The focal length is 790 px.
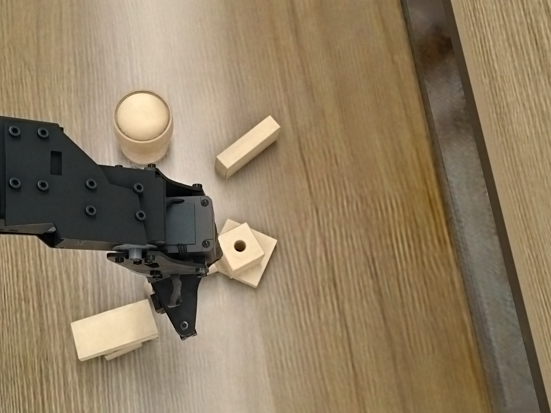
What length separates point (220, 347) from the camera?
636 millimetres

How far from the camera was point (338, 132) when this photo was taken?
70.4 centimetres

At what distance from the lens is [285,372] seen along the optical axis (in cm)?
63.6

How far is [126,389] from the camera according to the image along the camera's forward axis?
61.7cm

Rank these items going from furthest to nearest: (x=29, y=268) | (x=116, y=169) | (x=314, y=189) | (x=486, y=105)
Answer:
(x=314, y=189)
(x=29, y=268)
(x=486, y=105)
(x=116, y=169)

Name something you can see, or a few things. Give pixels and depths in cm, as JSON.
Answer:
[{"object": "rectangular wooden block", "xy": [103, 338], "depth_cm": 58.3}, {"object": "wooden cube", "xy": [230, 242], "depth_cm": 62.2}]

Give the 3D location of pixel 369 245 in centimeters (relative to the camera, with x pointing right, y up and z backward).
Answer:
(8.1, -3.3, -67.7)

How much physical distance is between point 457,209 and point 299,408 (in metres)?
0.222

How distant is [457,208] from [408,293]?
3.59 inches

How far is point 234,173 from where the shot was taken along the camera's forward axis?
68.0 centimetres

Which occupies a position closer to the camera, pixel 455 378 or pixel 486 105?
pixel 486 105

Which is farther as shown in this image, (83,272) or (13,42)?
(13,42)

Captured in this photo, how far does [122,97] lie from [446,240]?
0.299m

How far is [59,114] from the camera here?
676 millimetres

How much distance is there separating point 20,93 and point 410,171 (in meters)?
0.345

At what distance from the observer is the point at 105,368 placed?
62.0cm

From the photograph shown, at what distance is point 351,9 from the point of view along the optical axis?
29.24 inches

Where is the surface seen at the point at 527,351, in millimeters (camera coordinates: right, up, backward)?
(172, -99, -542)
